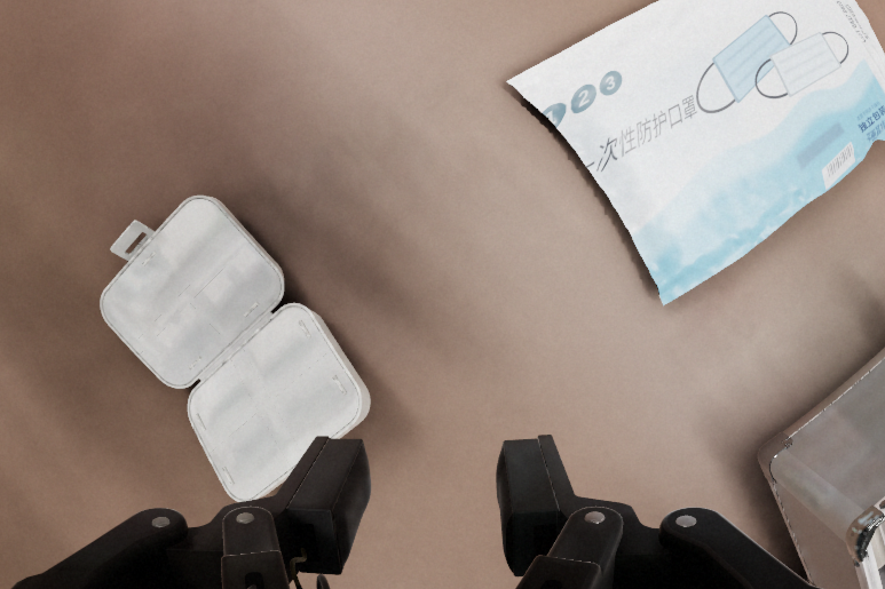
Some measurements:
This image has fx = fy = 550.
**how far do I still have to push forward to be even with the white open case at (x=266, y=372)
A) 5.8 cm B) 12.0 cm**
B)

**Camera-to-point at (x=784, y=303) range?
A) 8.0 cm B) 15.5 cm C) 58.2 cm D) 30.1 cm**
D)

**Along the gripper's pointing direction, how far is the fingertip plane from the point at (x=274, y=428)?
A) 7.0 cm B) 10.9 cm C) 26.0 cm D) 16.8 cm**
B)

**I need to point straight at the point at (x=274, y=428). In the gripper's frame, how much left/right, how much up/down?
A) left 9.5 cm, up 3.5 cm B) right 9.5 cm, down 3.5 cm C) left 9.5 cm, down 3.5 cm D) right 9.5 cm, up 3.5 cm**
C)

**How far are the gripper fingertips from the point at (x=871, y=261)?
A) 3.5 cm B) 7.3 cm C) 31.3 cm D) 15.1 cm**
C)

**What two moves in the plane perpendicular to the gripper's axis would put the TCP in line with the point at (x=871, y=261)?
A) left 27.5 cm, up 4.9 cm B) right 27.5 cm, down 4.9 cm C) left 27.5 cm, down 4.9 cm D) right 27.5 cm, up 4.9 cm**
D)

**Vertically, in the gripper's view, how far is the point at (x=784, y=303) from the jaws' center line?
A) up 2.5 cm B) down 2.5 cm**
A)

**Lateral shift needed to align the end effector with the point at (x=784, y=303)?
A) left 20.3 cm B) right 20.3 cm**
B)

